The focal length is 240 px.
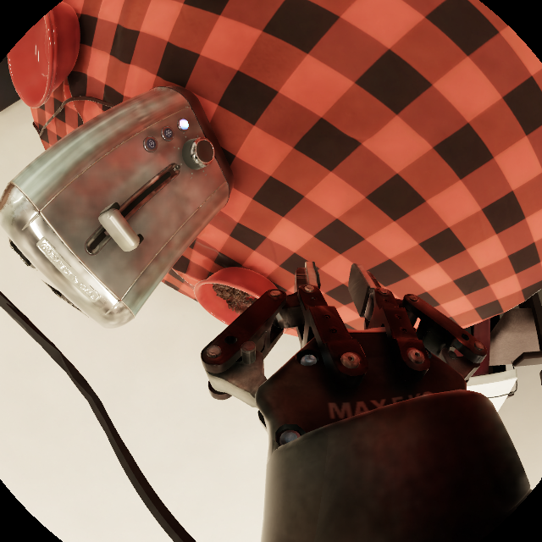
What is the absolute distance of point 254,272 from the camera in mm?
344

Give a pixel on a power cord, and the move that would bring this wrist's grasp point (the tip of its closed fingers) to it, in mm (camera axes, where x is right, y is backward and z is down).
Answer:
(96, 100), offset (-259, -9, -213)

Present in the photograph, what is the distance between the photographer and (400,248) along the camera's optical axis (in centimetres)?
23.1

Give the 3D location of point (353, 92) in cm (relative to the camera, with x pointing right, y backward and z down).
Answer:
(6.2, -13.3, -13.3)

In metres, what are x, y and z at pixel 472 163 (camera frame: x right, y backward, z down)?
(0.168, -0.130, -0.090)

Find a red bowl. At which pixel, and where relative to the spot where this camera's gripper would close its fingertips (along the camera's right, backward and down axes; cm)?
[257,284], offset (-6.4, -15.4, 1.6)

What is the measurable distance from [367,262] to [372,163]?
0.125 m

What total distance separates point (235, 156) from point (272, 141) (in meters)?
0.043

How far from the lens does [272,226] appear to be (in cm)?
27.3

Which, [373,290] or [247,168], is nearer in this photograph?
[373,290]

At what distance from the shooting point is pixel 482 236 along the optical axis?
17.3 cm

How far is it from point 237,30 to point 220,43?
1.9 centimetres

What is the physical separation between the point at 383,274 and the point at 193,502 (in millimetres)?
824

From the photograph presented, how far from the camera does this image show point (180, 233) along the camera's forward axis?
0.178 meters

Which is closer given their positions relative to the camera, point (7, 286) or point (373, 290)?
point (373, 290)

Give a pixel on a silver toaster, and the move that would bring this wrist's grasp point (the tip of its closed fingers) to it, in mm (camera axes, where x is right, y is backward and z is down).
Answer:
[157, 148], offset (-128, 26, -92)

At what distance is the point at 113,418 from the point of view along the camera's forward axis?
1.361 ft

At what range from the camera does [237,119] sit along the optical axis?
18.1 cm

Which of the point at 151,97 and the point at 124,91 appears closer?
the point at 151,97

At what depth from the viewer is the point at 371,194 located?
197 mm
